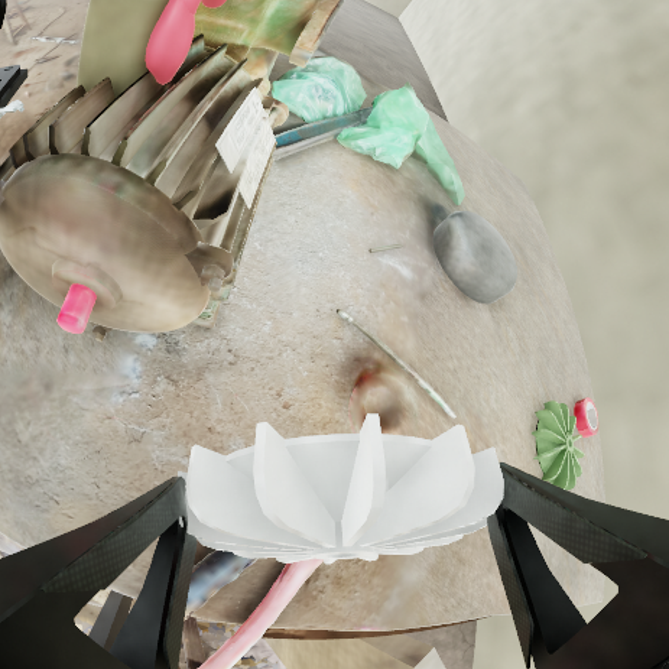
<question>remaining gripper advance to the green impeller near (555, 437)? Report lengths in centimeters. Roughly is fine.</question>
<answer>approximately 18 centimeters</answer>
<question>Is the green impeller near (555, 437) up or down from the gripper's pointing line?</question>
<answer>down</answer>
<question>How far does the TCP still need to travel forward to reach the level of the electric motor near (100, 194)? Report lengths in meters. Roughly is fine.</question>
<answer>approximately 0.02 meters</answer>
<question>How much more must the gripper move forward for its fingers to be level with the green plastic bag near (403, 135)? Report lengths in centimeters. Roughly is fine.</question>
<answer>approximately 34 centimeters</answer>
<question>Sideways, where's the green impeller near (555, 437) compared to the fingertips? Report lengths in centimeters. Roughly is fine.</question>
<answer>24 centimeters right</answer>
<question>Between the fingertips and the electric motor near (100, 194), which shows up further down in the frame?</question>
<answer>the fingertips</answer>
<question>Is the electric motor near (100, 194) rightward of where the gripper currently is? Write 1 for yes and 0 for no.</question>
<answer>0</answer>
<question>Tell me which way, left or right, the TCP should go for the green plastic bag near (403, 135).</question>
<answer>right</answer>
